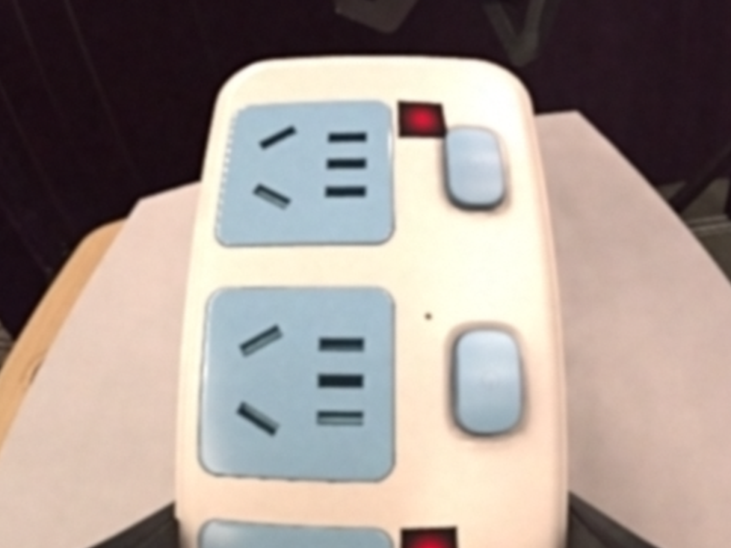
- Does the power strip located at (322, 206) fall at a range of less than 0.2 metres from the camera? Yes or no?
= yes
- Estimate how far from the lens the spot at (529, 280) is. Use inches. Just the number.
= 3.3
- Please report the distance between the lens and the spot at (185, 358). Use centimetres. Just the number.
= 8.2
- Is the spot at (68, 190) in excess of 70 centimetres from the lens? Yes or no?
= yes
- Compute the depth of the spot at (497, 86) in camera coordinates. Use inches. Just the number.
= 3.9
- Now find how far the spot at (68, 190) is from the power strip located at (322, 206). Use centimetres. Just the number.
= 161.3
